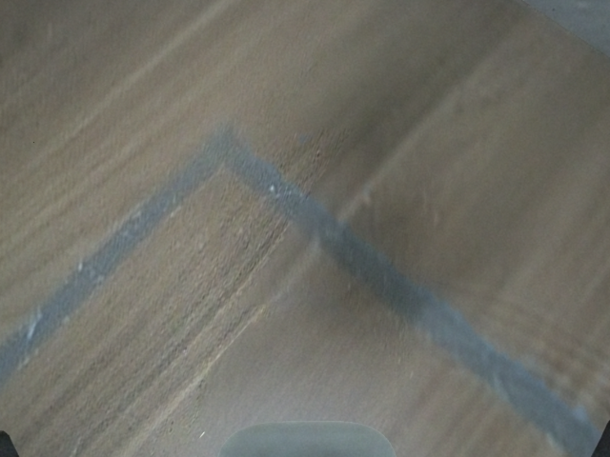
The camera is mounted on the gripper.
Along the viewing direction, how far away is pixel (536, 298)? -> roughly 263 mm
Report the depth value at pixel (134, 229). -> roughly 275 mm
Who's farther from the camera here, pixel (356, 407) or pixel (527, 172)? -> pixel (527, 172)
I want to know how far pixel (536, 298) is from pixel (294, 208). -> roughly 154 mm
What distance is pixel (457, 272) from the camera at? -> roughly 267 mm
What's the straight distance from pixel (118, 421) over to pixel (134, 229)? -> roughly 110 mm
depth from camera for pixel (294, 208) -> roughly 278 mm
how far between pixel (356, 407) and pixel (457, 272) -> roughly 99 mm
